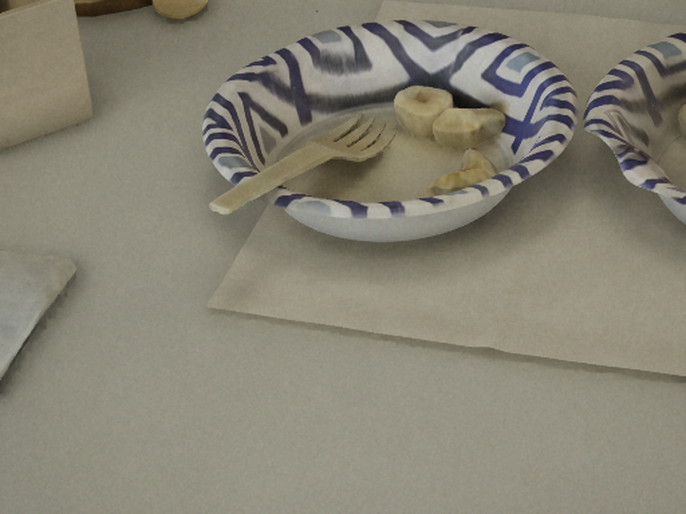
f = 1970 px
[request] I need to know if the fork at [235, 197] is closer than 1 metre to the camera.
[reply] yep
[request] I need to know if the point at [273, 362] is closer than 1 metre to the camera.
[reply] yep
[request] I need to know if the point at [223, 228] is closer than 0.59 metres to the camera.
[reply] nope
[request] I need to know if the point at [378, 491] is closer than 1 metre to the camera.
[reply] yep
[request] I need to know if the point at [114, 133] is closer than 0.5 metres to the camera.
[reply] nope
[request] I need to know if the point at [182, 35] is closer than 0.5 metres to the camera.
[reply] nope
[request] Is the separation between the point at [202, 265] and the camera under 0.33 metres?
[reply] nope
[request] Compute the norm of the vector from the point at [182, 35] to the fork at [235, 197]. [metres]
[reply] 0.224
